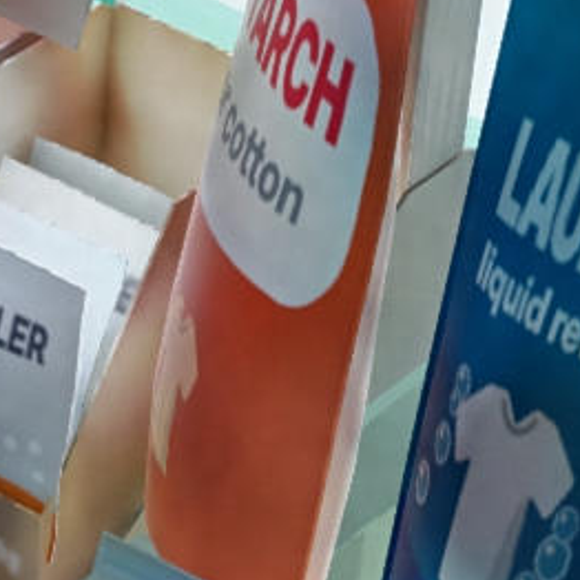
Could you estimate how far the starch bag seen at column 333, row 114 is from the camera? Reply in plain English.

The camera depth at the starch bag seen at column 333, row 114 is 4.1 ft.

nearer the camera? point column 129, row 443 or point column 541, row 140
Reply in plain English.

Of point column 129, row 443 and point column 541, row 140, nearest the camera position is point column 541, row 140.

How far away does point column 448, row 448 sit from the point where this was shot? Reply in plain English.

Point column 448, row 448 appears at a camera distance of 4.1 ft.

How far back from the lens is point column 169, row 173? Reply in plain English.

Point column 169, row 173 appears at a camera distance of 4.9 ft.

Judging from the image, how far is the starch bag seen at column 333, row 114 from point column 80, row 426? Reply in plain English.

Going straight from the starch bag seen at column 333, row 114 to point column 80, row 426 covers 0.6 ft.

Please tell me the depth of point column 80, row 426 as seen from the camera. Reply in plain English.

Point column 80, row 426 has a depth from the camera of 4.5 ft.

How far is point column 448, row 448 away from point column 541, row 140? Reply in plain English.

Point column 448, row 448 and point column 541, row 140 sit about 0.4 ft from each other.

